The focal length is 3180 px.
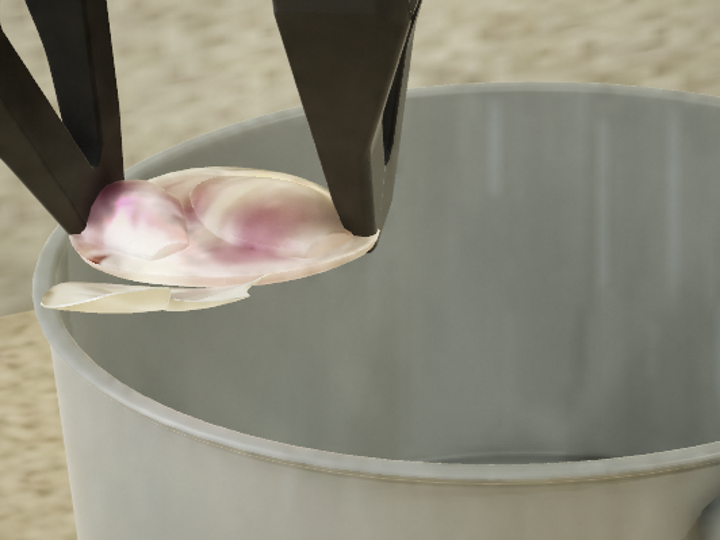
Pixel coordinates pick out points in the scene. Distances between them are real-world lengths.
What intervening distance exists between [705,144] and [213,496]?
6.48 inches

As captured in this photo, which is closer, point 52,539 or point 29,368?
point 52,539

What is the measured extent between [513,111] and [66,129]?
161 mm

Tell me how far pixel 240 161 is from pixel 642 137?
3.23 inches

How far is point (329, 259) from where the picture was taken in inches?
19.88

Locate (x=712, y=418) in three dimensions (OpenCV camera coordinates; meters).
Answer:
(0.073, 0.031, 0.660)

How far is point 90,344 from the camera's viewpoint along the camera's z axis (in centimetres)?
59.9

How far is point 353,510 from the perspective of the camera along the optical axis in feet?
1.657

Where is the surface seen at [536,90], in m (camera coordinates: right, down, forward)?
(0.036, -0.037, 0.647)

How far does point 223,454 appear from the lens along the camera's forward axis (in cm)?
51.3

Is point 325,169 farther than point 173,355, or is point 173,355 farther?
point 173,355

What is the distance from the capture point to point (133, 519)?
53.9cm

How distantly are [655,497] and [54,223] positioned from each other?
28.5 cm

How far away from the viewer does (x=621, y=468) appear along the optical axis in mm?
495

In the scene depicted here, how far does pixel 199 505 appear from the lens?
0.522m

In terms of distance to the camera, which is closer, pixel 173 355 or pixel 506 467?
pixel 506 467

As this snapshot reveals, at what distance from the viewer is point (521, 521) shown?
500 millimetres
